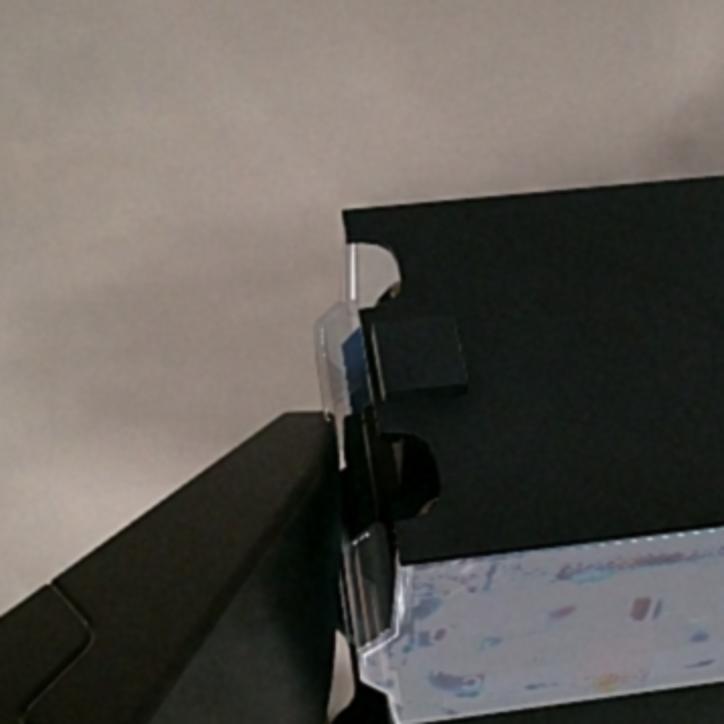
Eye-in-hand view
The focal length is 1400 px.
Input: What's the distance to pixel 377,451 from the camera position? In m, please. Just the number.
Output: 0.098
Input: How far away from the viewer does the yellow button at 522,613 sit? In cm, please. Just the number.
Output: 9.0
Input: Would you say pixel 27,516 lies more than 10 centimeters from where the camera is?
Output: yes
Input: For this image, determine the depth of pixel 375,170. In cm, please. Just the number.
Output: 13.6
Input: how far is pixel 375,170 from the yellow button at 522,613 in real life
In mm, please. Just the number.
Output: 59
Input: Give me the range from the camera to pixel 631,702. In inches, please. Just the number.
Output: 4.1
